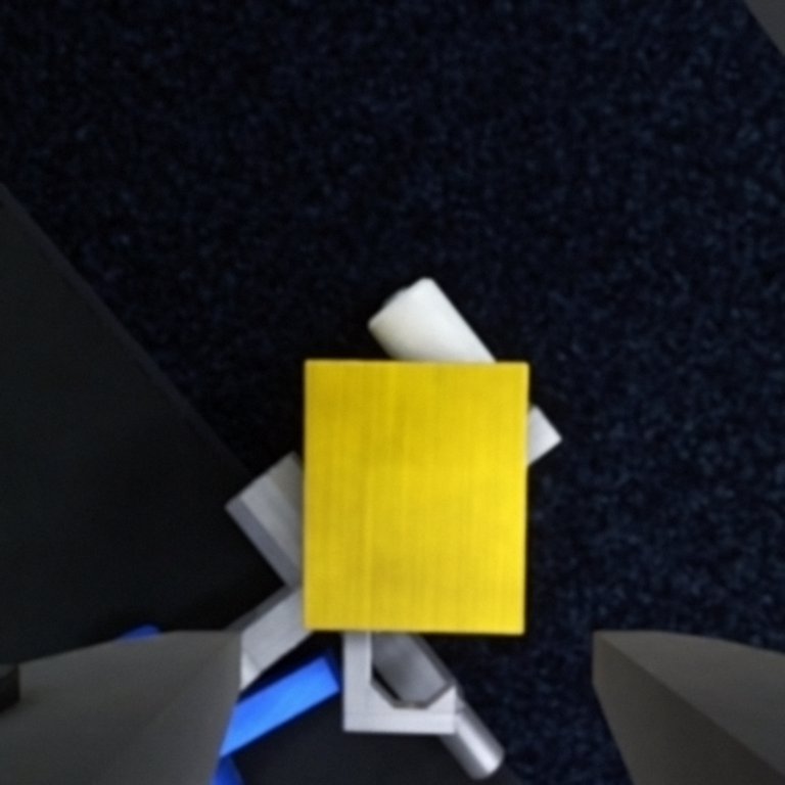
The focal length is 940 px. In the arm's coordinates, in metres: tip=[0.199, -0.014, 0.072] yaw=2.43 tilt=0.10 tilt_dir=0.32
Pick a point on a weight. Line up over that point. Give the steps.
Weight: pixel (402, 434)
Going straight down, the gripper lands at: (419, 603)
Gap right in the image ≈ -0.004 m
Gap up in the image ≈ 0.027 m
Image right, in the arm's axes = (cos(yaw), sin(yaw)) = (cos(2.43), sin(2.43)) = (-0.757, 0.653)
Image up, in the arm's axes = (-sin(yaw), cos(yaw)) = (-0.653, -0.757)
Move = gap right × image right + gap up × image up = -0.004 × (-0.757, 0.653) + 0.027 × (-0.653, -0.757) = (-0.015, -0.023) m
Target = tip + move = (0.199, -0.014) + (-0.015, -0.023) = (0.184, -0.037) m
Distance to move = √((-0.015)² + (-0.023)²) = 0.027 m
Lined up to begin with (within 0.02 m)? 0.027 ≥ 0.02, so no
